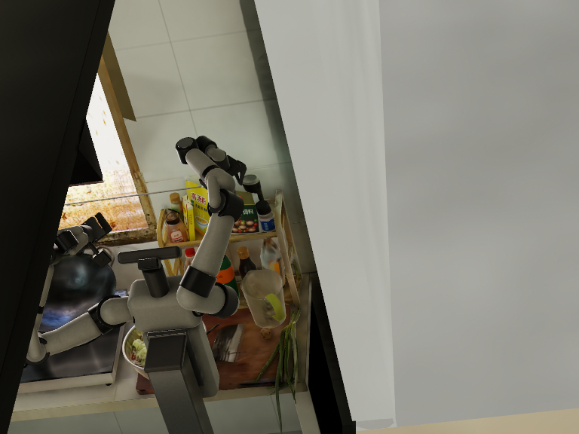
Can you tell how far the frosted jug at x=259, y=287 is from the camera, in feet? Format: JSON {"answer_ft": 14.9}
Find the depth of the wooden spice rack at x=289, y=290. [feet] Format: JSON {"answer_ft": 15.2}
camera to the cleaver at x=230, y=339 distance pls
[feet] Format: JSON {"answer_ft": 14.7}
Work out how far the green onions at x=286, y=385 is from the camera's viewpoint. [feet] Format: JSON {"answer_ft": 14.1}
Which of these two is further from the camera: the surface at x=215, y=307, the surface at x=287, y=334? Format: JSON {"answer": "surface at x=287, y=334"}
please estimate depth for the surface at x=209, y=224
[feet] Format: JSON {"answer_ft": 12.5}
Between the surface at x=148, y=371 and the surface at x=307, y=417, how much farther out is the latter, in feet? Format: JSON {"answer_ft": 2.2}
